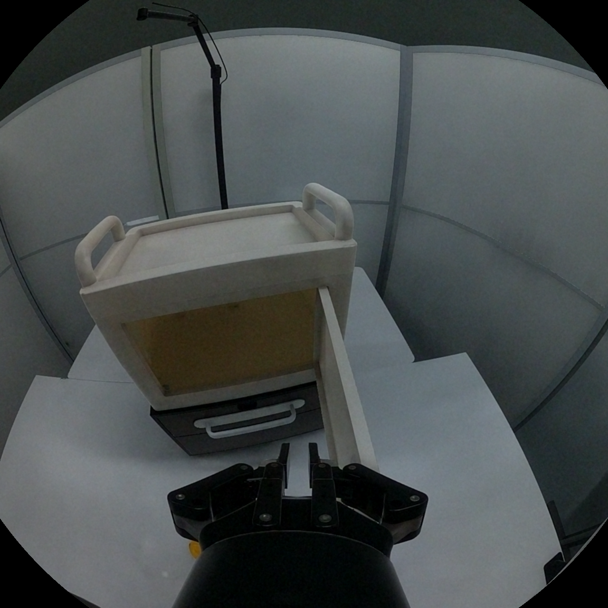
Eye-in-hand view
The distance from the camera to the cream white cabinet at column 285, row 267 is 28.2 centimetres.
The photo places the dark brown drawer cabinet at column 209, row 437 at a depth of 44.6 centimetres.
The depth of the surface at column 457, row 395 is 61.3 centimetres.
The distance of the surface at column 449, row 460 from the cream white cabinet at column 285, row 267 is about 58.5 centimetres.
The surface at column 422, row 58 lies at a distance from the dark brown drawer cabinet at column 209, row 437 of about 139.7 centimetres.
